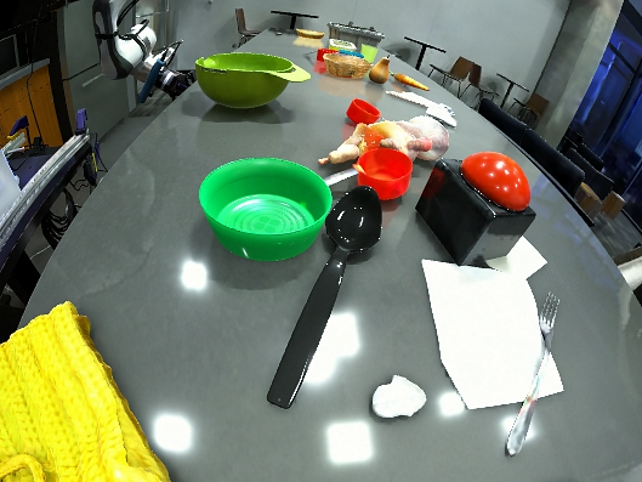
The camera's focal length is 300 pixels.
1. Of the white napkin located at (476,341) and the green small bowl located at (274,197), is the latter farther from the camera?
Yes
2. How far back from the lens is the black spoon located at (354,221) (cm)? Round it.
About 30 centimetres
3. Tell me whether the push button case located at (494,203) is closer to the camera than the red measuring cup located at (392,168).
Yes
4. Less than 40 centimetres from the camera: is that where pixel (539,359) is?
Yes
5. Please tell me the depth of the lime green mixing bowl located at (239,84) as seen from the camera. (in cm) Round it.
About 43 centimetres
6. Give me the range from the camera to pixel (47,109). (in cm) Round it.
About 137 centimetres
